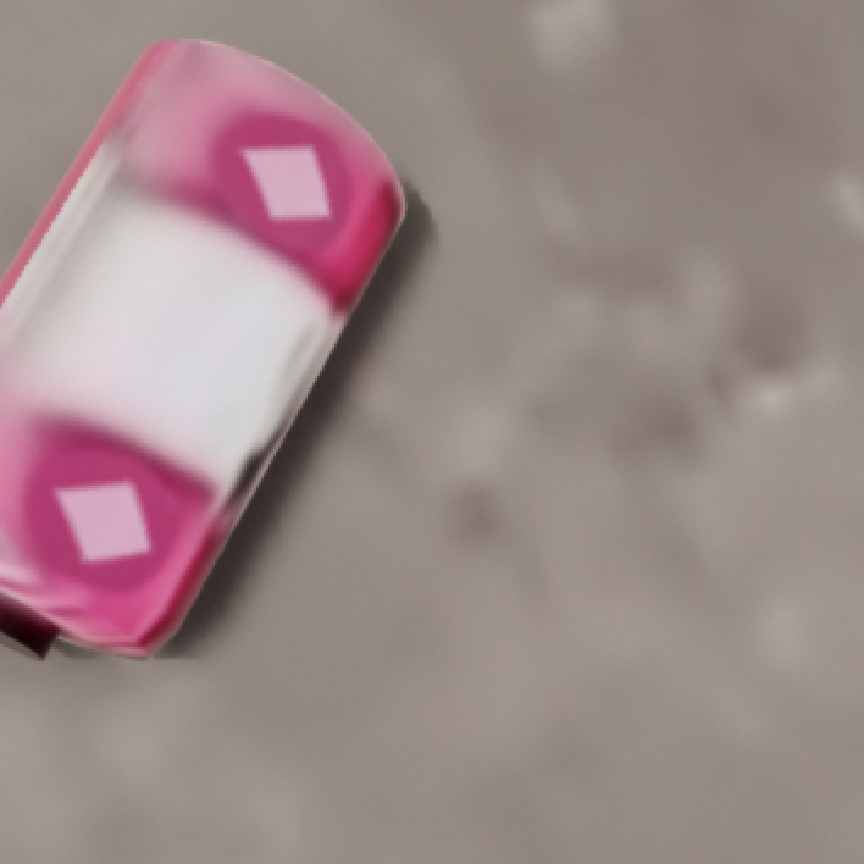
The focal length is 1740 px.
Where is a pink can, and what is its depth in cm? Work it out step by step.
Location: (240, 306)
Opposite edges: (4, 275), (280, 441)
Size in the image = sqrt((280 - 4)^2 + (441 - 275)^2) = 322 px
Actual size ≈ 5.6 cm
Distance = focal length * actual size / size in the image = 1740 * 5.6 / 322 = 30.3 cm
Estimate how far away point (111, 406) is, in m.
0.293
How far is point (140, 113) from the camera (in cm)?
31.1
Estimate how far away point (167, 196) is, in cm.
30.2
